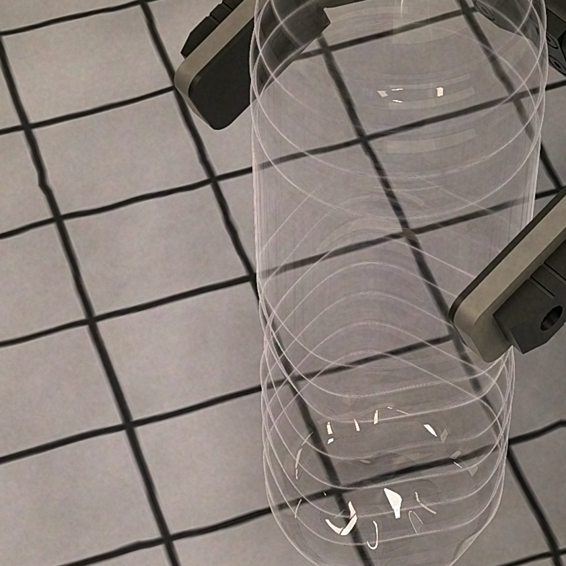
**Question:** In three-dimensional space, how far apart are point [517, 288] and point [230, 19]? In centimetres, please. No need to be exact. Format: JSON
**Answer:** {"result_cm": 10}

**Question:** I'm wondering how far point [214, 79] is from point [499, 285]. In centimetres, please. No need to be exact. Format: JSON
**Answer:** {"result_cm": 9}

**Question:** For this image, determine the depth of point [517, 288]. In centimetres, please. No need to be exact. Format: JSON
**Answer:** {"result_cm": 47}

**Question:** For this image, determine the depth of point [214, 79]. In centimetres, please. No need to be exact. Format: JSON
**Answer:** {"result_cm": 51}

